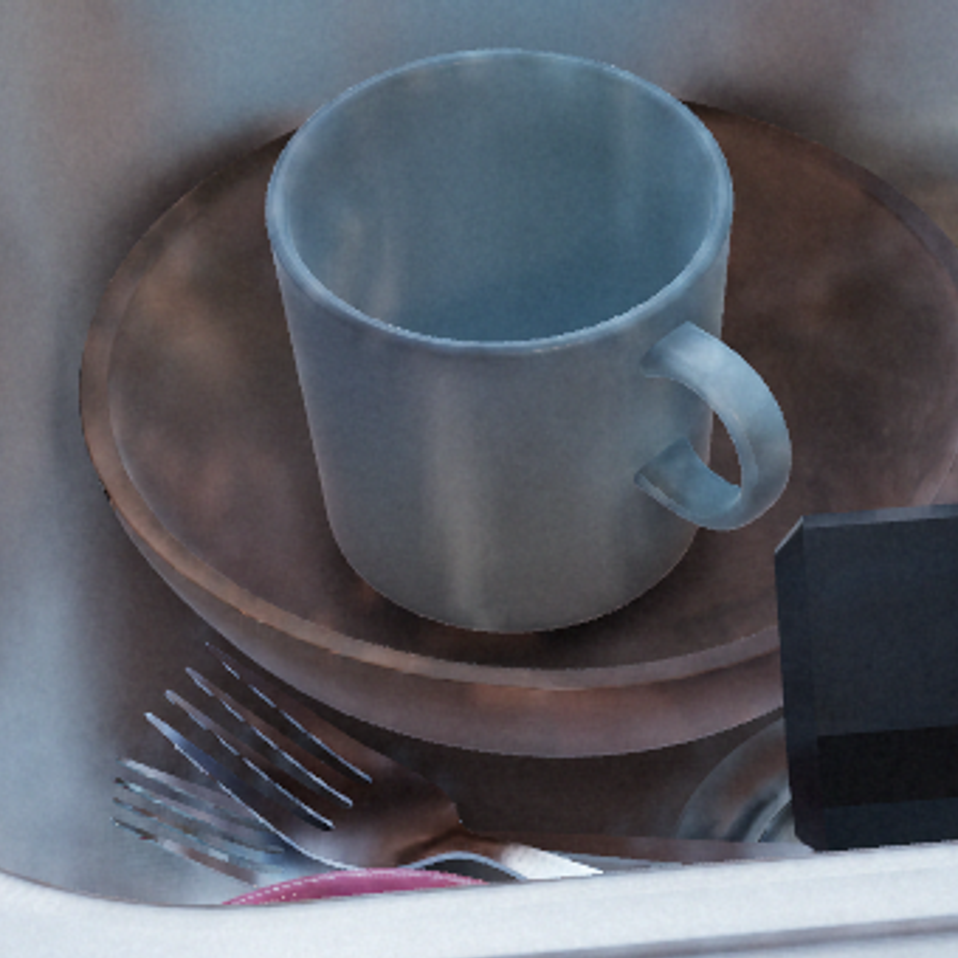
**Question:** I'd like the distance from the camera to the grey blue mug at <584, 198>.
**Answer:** 1085 mm, roughly.

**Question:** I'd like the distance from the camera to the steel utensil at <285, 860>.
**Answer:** 1033 mm, roughly.

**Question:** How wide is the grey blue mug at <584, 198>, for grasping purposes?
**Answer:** I'd say 86 mm.

